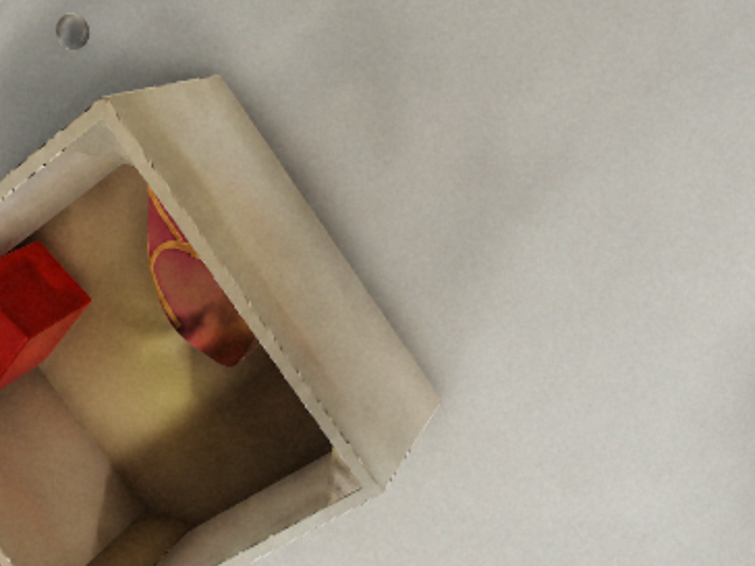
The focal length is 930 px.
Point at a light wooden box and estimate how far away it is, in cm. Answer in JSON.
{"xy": [61, 490], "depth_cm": 32.8}
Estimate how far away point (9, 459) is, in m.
0.317
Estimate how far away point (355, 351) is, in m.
0.286
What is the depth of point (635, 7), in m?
0.269
